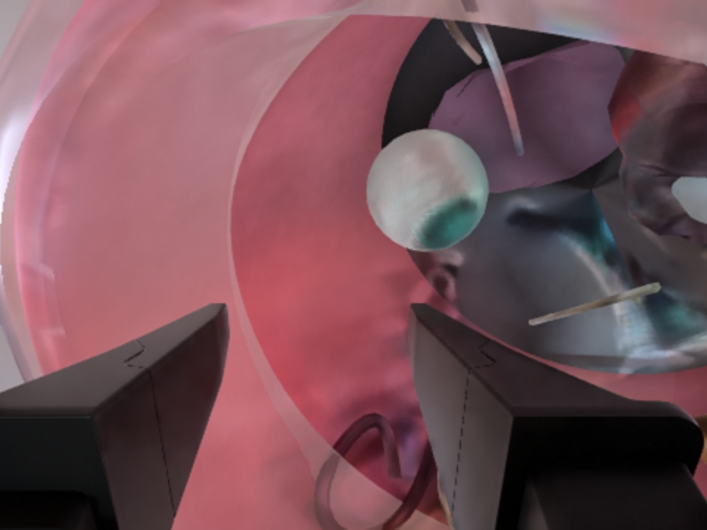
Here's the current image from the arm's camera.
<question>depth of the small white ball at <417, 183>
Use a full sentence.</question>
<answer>The small white ball at <417, 183> sits 8.5 in from the camera.</answer>
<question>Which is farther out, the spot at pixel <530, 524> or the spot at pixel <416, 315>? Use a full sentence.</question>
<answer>Checking the spot at pixel <530, 524> against the spot at pixel <416, 315>, the farther from the camera turns out to be the spot at pixel <416, 315>.</answer>
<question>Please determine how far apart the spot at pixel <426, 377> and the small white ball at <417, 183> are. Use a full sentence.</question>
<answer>The real-world distance between the spot at pixel <426, 377> and the small white ball at <417, 183> is approximately 3.3 in.</answer>
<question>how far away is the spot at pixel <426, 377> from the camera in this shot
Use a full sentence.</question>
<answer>The spot at pixel <426, 377> lies at roughly 5.9 in from the camera.</answer>
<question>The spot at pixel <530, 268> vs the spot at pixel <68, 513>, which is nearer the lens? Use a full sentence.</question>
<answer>Looking at the spot at pixel <530, 268> and the spot at pixel <68, 513>, the camera sits closer to the spot at pixel <68, 513>.</answer>
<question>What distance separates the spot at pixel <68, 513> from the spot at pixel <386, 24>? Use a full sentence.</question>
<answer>The direct distance between the spot at pixel <68, 513> and the spot at pixel <386, 24> works out to 6.3 in.</answer>
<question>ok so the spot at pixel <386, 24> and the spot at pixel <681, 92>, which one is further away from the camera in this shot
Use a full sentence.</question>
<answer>Seen from the camera, of the spot at pixel <386, 24> and the spot at pixel <681, 92> the further one is the spot at pixel <386, 24>.</answer>
